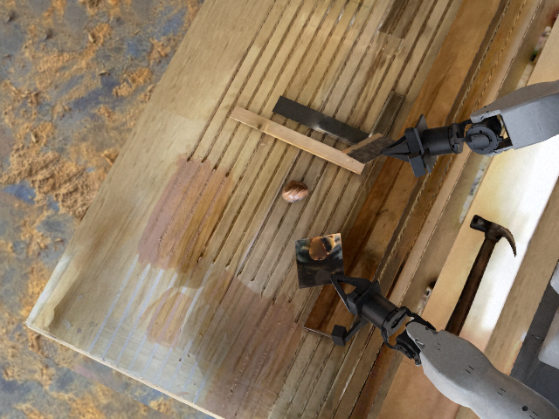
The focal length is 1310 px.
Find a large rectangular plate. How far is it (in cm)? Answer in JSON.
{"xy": [310, 269], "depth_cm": 265.7}
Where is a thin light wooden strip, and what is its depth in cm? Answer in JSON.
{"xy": [317, 146], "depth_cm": 283.1}
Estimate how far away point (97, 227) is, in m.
2.78
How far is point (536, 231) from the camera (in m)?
2.81
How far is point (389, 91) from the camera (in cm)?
288.5
